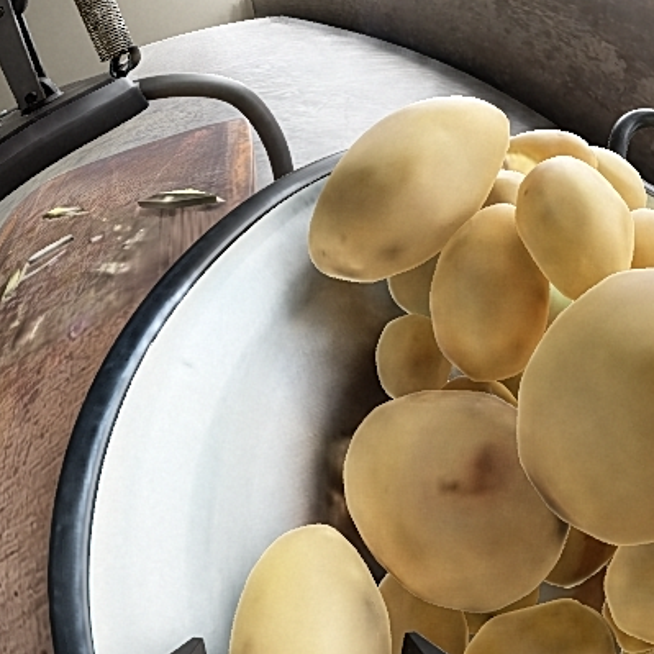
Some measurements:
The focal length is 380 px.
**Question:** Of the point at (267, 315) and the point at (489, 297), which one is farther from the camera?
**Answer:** point at (267, 315)

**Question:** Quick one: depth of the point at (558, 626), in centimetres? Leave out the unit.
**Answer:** 7.1

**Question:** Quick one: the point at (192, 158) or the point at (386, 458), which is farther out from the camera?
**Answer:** point at (192, 158)

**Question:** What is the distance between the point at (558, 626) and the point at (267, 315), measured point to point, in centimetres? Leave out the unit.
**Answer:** 16.2

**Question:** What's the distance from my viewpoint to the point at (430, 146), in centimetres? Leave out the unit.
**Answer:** 13.0

